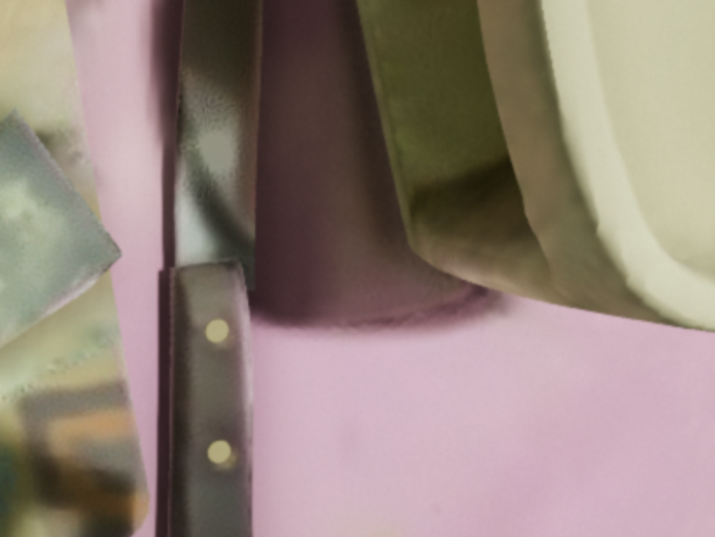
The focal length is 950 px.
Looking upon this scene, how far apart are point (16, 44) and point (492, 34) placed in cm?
10.3

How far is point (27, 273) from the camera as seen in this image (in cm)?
17.1

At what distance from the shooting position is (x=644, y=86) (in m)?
0.122

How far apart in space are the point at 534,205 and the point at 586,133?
0.057 feet

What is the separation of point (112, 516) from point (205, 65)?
0.095 metres

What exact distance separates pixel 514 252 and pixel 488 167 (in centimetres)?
4.8

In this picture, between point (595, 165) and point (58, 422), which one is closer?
point (595, 165)

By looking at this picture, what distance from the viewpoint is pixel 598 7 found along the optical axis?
0.392 ft

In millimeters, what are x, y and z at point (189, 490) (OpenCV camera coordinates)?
(-34, 45, 189)

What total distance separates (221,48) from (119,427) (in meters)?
0.080

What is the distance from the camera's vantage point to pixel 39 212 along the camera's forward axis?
0.561 ft

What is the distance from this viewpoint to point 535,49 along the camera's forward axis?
0.110 metres

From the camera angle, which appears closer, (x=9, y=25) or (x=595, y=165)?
(x=595, y=165)

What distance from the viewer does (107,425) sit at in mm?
192

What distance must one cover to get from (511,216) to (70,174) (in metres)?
0.086

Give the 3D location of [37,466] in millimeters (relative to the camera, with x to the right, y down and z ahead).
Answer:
(-66, 41, 189)

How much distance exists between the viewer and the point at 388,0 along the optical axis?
0.185 m

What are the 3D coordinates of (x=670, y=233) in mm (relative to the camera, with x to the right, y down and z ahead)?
(40, -4, 125)

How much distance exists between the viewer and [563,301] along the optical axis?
13.6 cm

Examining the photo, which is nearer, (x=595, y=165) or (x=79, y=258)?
(x=595, y=165)

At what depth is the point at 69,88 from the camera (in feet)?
0.603
